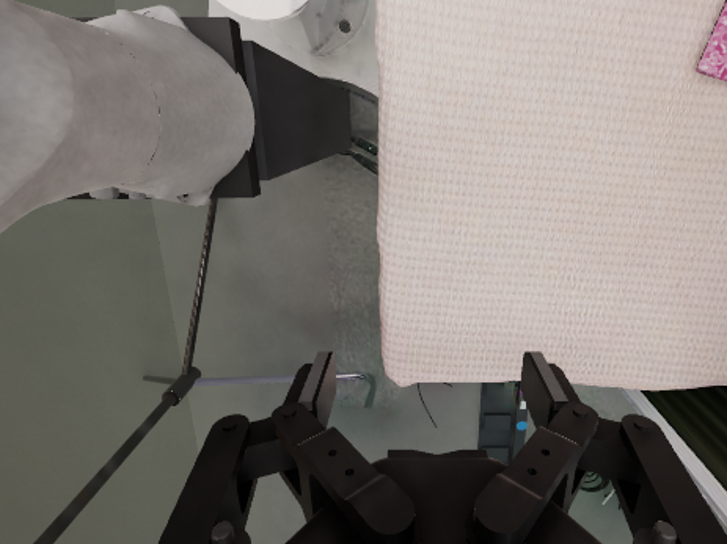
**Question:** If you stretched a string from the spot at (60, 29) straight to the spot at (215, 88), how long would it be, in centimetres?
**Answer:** About 14.6 centimetres apart.

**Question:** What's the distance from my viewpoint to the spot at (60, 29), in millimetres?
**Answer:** The spot at (60, 29) sits about 246 millimetres away.

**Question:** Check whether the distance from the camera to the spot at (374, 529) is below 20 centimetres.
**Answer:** Yes

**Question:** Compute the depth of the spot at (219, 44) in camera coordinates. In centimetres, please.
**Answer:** Around 41.2 centimetres.

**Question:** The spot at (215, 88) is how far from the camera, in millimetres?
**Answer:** It's 384 millimetres away.

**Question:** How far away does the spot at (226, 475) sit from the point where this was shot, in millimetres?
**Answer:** About 124 millimetres from the camera.

